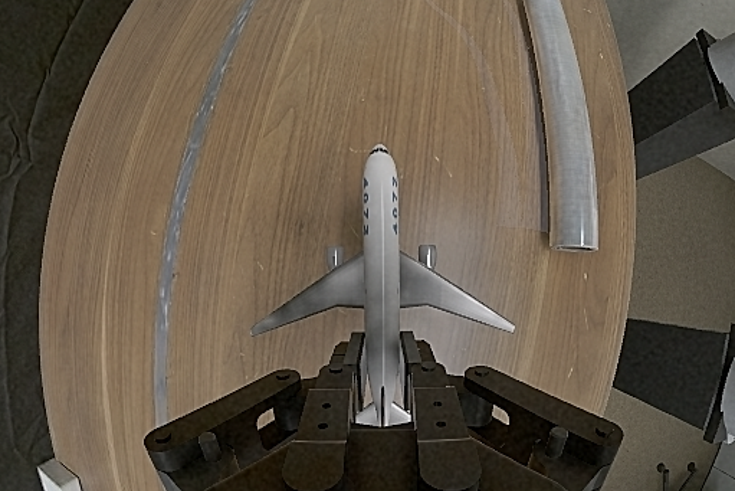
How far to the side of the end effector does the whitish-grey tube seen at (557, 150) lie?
0.149 m right
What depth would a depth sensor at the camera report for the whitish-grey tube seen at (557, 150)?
roughly 0.236 m
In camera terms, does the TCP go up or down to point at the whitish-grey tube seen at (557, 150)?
up
